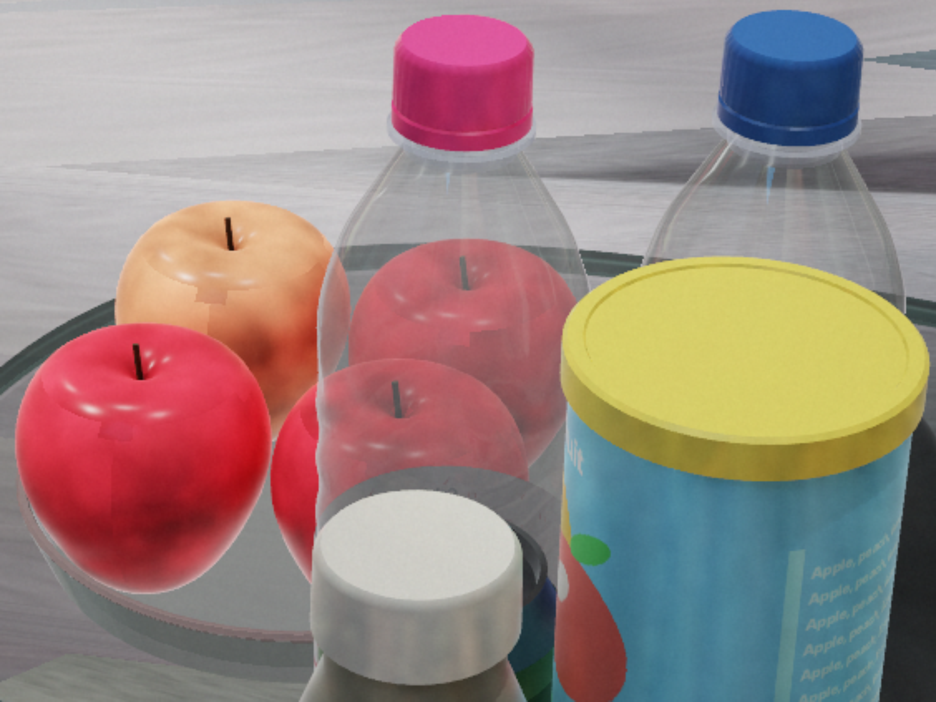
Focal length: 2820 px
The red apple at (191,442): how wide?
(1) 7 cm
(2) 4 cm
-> 1
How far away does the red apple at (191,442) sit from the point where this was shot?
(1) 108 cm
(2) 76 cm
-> 2
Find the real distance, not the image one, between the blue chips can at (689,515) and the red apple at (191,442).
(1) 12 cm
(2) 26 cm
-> 2
